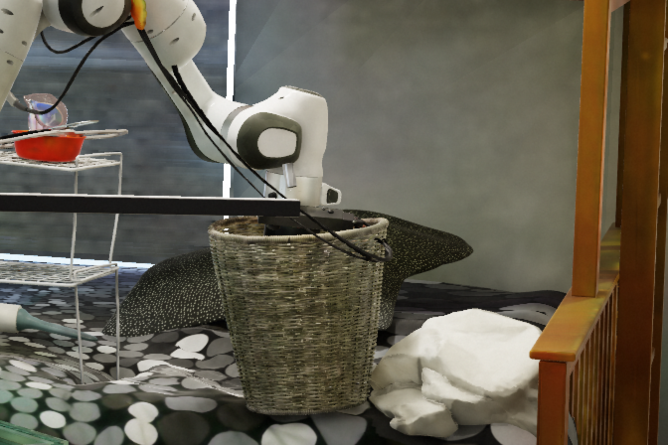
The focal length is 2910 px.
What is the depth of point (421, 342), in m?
4.438
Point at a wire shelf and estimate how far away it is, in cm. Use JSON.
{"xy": [79, 164], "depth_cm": 472.7}
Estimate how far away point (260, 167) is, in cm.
438.6
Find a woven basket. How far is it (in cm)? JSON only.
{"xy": [358, 278], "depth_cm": 437.6}
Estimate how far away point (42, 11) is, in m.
4.163
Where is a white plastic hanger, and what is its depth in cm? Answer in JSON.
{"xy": [70, 132], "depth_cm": 470.4}
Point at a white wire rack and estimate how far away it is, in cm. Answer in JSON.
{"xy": [8, 272], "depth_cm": 477.6}
